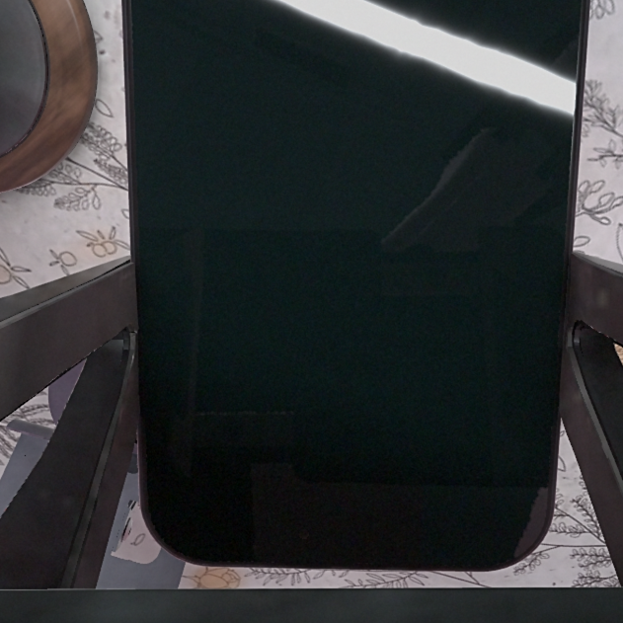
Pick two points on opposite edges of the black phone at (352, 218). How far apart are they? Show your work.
Physical size: about 7.1 cm
Opposite edges: (129, 218), (575, 218)
Size in the image = 575 - 129 = 446 px
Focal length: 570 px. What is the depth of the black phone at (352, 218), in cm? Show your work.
Distance from the camera = focal length * physical size / size in the image = 570 * 7.1 / 446 = 9.1 cm
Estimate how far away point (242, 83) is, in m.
0.088
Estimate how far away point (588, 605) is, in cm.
2.2
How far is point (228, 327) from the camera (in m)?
0.094
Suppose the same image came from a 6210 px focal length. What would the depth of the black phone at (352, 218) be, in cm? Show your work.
Distance from the camera = focal length * physical size / size in the image = 6210 * 7.1 / 446 = 98.9 cm
